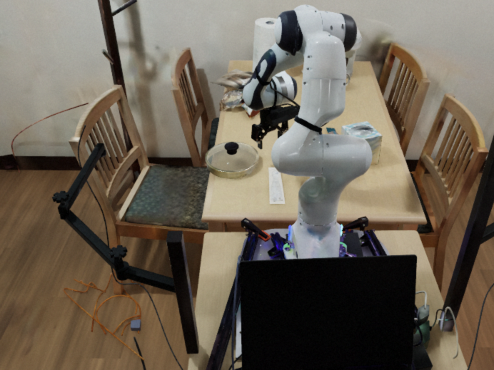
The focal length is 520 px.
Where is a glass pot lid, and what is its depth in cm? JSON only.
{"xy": [220, 162], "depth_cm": 191.7}
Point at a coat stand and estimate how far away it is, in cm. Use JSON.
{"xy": [115, 64], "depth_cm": 249.8}
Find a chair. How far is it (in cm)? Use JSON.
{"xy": [181, 90], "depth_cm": 251.2}
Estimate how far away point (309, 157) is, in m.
1.276
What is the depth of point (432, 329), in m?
1.363
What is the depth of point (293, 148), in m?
1.278
